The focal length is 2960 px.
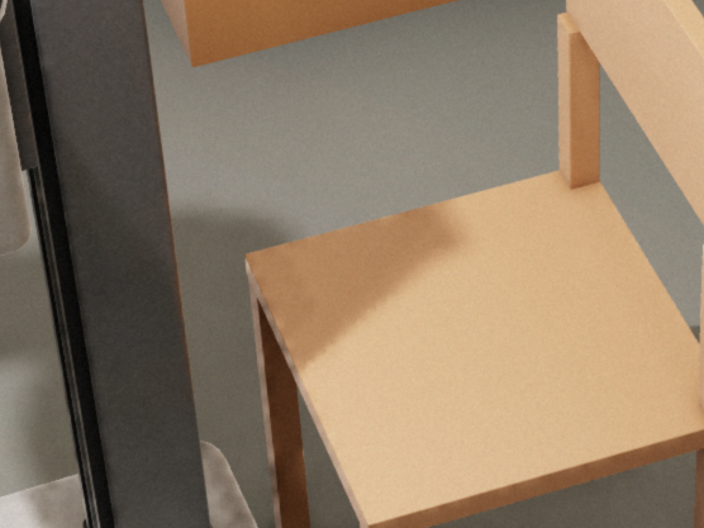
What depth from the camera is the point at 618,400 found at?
9.891 ft

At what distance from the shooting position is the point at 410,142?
4.013m

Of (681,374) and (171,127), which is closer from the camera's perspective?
(681,374)

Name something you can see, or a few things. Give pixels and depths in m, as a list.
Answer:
- chair (521,346): 3.080 m

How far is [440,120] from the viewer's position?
13.262 feet

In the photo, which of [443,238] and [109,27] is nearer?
[109,27]

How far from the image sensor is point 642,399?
9.889 ft

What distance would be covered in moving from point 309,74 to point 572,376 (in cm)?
118.7

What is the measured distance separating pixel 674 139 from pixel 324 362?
0.449 m

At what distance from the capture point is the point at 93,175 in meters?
2.703

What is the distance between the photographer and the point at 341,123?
4050 mm

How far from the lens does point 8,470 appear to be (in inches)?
142.15

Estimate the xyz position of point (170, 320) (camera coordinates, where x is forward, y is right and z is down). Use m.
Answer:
(2.857, -0.175, 0.055)

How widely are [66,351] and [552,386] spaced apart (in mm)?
505

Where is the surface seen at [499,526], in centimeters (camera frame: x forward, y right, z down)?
(350.1, 17.4, 30.9)

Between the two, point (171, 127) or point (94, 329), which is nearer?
point (94, 329)

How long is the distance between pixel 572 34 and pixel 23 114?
2.370 ft

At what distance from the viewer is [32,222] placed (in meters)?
3.938
